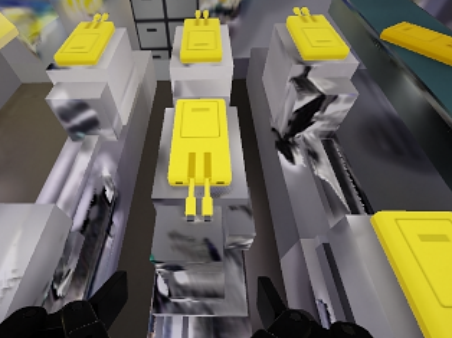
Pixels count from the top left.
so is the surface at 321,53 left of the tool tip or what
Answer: no
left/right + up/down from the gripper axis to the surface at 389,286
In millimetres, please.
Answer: right: 160; down: 18
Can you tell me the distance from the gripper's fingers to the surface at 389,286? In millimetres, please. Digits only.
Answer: 164
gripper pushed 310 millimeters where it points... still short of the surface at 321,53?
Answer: no
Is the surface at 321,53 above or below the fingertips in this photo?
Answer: above
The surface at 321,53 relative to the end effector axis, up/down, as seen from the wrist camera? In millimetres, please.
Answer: up: 258
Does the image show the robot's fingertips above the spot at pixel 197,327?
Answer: yes
